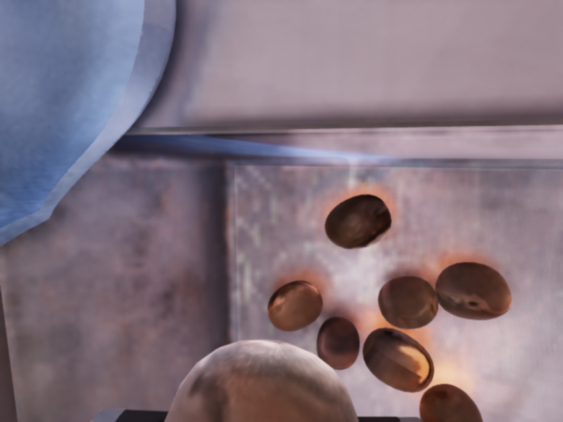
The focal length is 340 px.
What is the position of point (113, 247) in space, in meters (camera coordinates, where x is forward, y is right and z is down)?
(0.181, -0.089, 0.019)

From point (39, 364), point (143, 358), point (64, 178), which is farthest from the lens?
point (143, 358)

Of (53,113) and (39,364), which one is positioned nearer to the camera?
(53,113)

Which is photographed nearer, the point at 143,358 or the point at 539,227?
the point at 143,358

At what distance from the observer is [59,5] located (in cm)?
6.9

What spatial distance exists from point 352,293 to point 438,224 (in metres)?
0.09

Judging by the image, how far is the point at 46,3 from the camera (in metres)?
0.07

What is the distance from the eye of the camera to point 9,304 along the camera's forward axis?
0.13 meters

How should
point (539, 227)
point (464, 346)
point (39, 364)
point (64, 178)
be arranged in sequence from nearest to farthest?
point (64, 178), point (39, 364), point (539, 227), point (464, 346)

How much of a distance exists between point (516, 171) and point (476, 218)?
4.3 centimetres

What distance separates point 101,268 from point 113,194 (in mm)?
39

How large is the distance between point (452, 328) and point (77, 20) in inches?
12.29

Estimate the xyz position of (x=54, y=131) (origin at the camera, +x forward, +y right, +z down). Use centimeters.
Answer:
(8.1, -5.4, -1.9)

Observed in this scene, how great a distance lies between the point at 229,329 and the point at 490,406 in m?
0.23

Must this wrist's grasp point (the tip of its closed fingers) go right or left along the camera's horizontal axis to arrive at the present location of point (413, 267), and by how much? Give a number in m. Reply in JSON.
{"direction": "right", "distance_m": 0.114}

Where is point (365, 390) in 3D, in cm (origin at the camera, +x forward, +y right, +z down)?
(31.1, 7.7, 16.5)

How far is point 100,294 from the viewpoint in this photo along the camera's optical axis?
0.17 metres

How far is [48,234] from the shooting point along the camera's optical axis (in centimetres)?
14.5

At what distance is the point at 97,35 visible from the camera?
7.0 cm

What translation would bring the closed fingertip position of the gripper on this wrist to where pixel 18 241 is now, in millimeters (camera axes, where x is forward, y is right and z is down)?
(53, -98, -42)

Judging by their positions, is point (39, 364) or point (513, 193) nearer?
point (39, 364)

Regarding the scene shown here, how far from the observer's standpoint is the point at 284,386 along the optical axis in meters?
0.06

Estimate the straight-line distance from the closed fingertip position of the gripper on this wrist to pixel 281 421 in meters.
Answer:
0.03

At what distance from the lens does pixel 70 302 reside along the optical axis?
15.7cm

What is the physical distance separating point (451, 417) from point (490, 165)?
0.19 meters

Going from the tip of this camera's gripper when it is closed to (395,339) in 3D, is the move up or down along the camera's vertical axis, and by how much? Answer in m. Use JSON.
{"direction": "down", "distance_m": 0.046}

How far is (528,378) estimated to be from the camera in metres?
0.27
